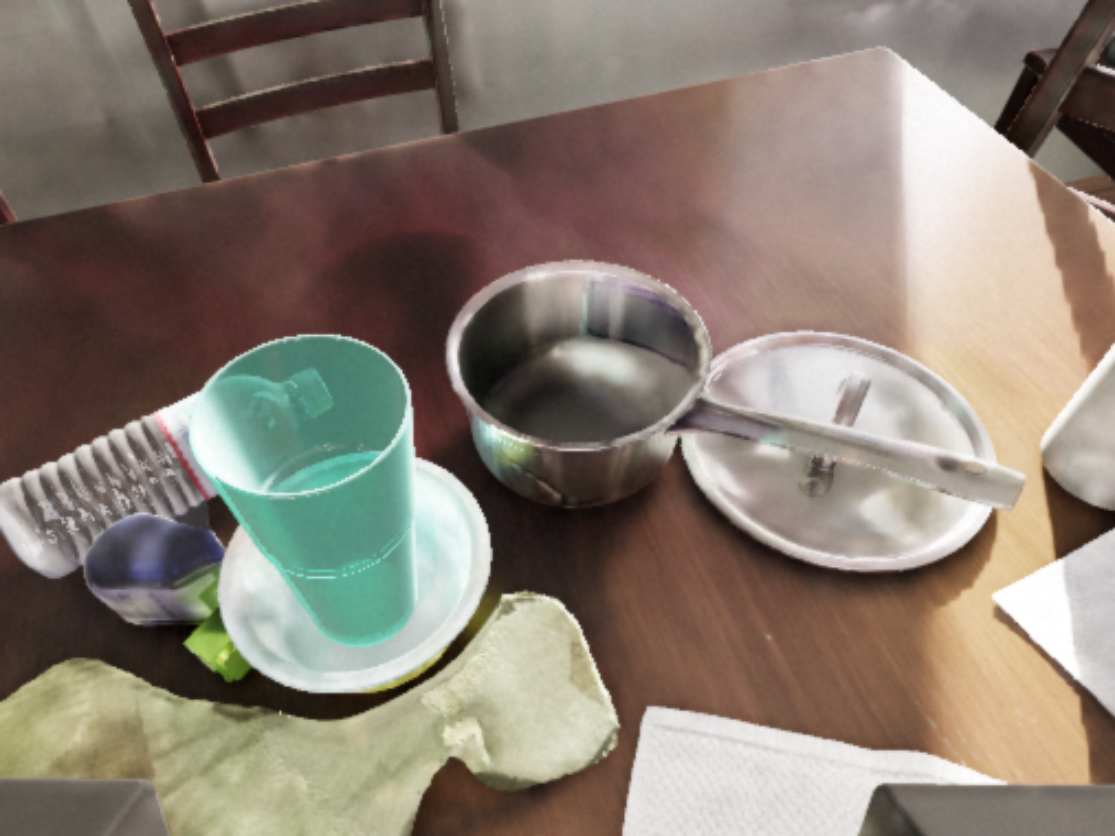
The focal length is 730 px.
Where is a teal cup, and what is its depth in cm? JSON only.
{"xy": [273, 447], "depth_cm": 34.5}
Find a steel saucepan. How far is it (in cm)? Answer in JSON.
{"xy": [539, 390], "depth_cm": 51.0}
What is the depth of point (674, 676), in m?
0.39
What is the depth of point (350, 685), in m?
0.33
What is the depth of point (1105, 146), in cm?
124.2
